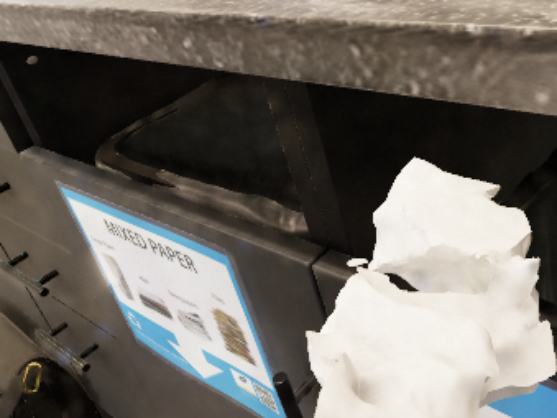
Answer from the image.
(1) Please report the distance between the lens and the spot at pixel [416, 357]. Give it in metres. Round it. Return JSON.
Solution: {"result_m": 0.18}
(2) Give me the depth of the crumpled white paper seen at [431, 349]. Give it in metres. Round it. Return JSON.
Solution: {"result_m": 0.19}
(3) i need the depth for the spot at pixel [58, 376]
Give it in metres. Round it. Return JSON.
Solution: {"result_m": 1.21}
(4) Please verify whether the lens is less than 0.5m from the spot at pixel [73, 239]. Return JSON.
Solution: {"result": false}
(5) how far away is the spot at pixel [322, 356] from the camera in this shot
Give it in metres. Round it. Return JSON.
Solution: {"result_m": 0.21}
